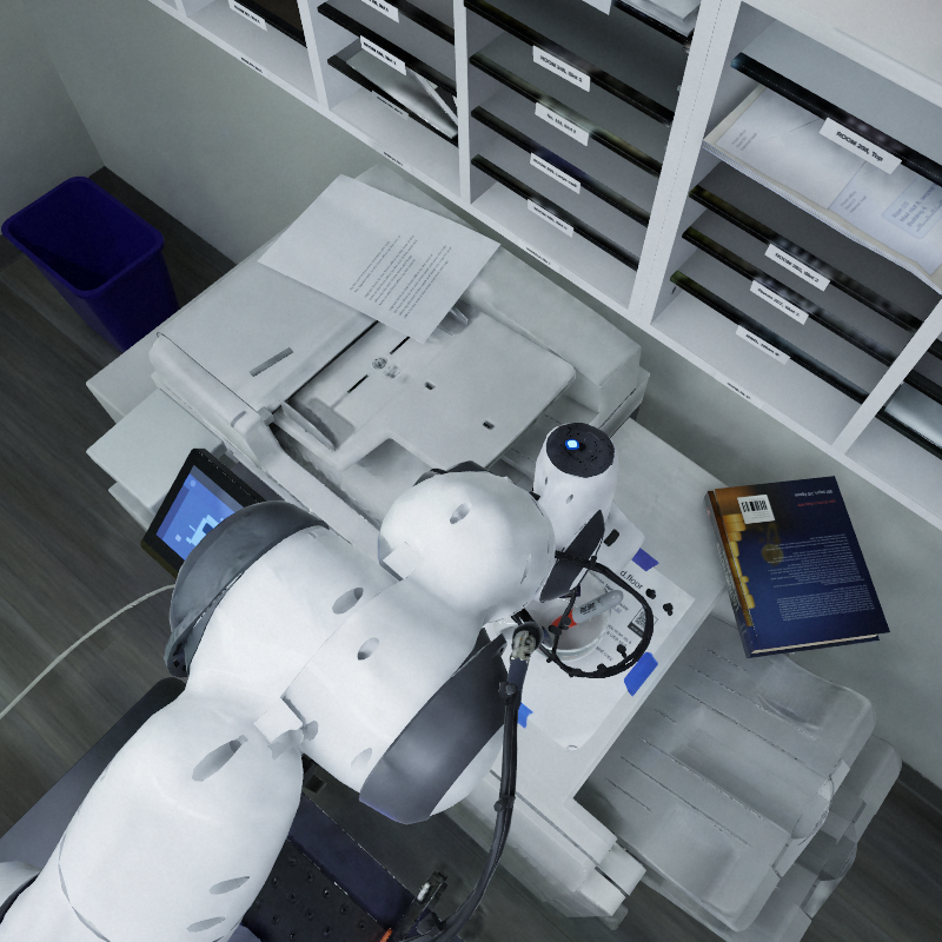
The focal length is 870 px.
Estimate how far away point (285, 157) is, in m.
1.924
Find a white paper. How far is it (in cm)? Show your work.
Pixel: (364, 234)
Endpoints: (301, 214), (462, 294)
Size in the image = √((462 - 301)² + (294 - 214)²) = 180 px
Physical size ≈ 28.3 cm
Depth = focal length · physical size / size in the image = 870 · 28.3 / 180 = 136.8 cm
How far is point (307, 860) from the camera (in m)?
0.952
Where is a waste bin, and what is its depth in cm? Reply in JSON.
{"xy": [119, 304], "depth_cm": 229.6}
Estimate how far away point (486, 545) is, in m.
0.538
